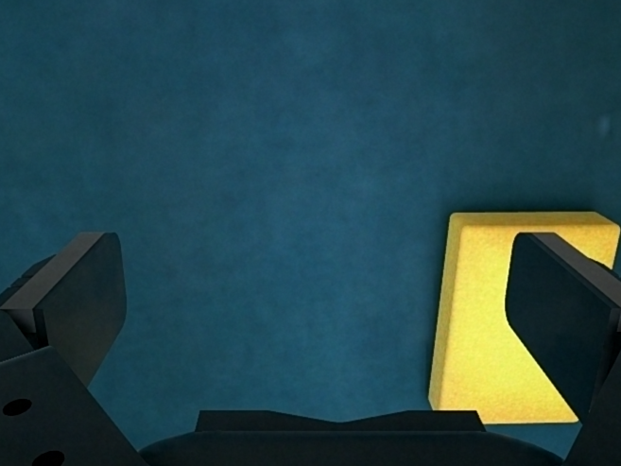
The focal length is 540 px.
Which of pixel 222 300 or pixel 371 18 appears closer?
pixel 371 18

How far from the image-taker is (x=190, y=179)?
234 millimetres

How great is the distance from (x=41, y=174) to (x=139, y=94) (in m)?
0.056

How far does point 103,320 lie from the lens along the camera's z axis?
0.107 meters

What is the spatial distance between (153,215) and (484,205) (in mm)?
147

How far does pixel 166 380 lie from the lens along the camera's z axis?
0.269 metres

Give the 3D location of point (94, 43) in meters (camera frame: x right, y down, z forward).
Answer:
(-0.086, -0.075, 0.213)

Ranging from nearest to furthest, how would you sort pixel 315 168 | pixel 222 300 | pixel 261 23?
pixel 261 23 → pixel 315 168 → pixel 222 300

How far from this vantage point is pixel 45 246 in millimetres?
241

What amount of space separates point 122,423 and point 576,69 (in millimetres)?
267

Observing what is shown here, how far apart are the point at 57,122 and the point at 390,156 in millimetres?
141

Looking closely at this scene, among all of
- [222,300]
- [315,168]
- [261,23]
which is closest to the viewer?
[261,23]

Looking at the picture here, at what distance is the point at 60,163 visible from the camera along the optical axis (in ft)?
0.750

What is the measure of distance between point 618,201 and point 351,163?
0.397 feet

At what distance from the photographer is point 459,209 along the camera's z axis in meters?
0.244

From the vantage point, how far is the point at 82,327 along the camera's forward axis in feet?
0.315

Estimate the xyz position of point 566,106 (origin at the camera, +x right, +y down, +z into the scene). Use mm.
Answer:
(107, -53, 230)

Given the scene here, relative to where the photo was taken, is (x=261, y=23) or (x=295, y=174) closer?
(x=261, y=23)

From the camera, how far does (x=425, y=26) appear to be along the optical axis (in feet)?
0.711

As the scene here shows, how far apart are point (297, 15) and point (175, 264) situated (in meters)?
0.120

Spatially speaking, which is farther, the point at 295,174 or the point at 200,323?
the point at 200,323

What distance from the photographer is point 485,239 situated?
227 mm

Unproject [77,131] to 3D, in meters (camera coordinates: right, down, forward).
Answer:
(-0.097, -0.042, 0.224)
